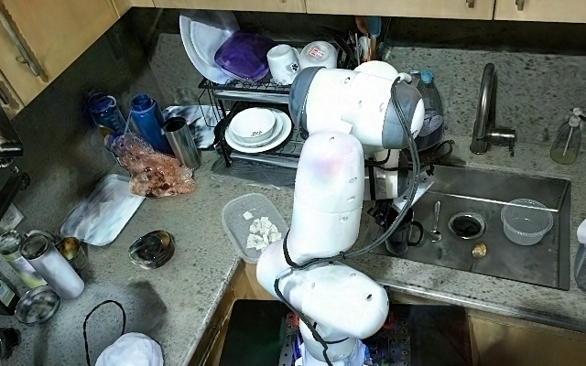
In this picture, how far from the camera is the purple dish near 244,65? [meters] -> 1.48 m
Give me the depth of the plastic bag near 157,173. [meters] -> 1.67 m
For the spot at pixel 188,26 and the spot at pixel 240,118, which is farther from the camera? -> the spot at pixel 240,118
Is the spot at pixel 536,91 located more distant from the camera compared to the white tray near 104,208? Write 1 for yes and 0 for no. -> 0
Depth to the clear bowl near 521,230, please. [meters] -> 1.55 m
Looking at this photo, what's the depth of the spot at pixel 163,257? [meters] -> 1.46 m
